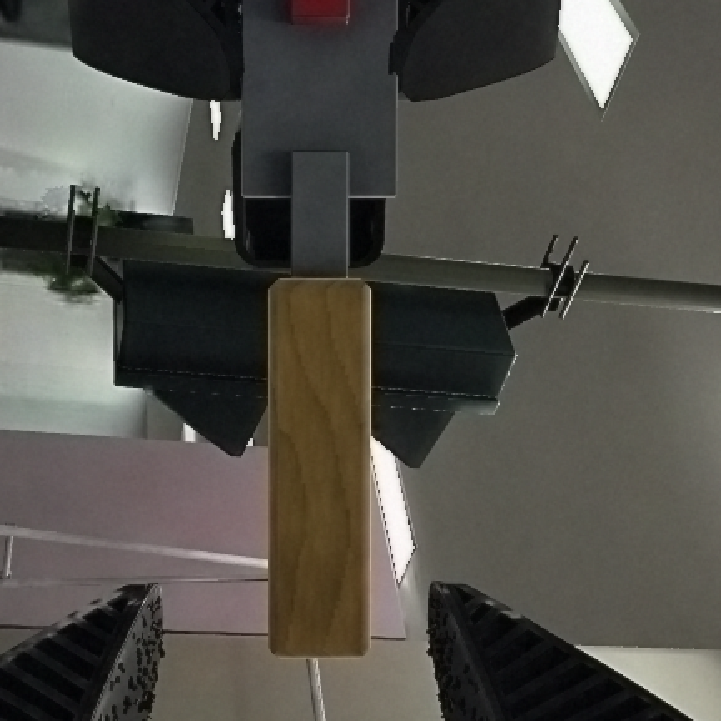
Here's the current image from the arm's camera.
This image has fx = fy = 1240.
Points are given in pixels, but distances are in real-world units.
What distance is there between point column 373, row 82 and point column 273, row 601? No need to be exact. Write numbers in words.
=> seven centimetres
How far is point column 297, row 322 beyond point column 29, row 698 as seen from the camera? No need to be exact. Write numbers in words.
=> four centimetres
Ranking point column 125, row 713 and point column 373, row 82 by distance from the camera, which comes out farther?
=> point column 373, row 82
